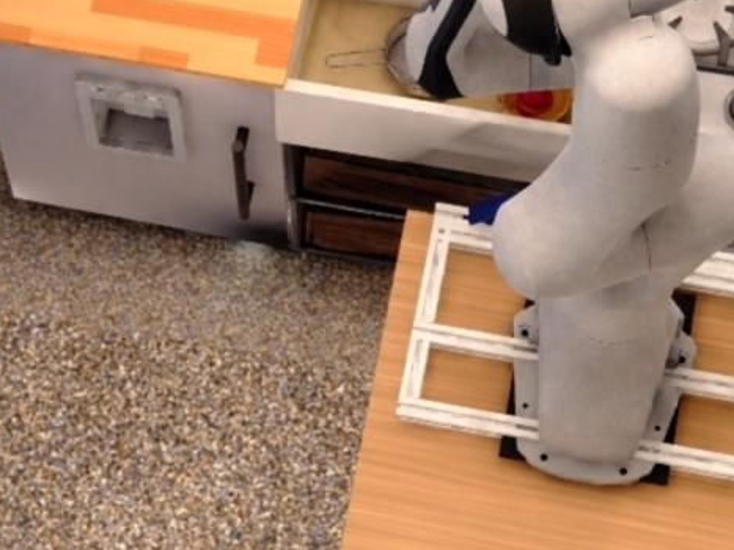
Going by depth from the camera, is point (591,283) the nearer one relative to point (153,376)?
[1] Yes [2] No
[1]
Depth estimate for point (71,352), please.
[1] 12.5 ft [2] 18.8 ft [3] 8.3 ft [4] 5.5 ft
[1]
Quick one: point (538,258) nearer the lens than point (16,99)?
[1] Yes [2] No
[1]
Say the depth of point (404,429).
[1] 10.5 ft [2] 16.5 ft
[1]
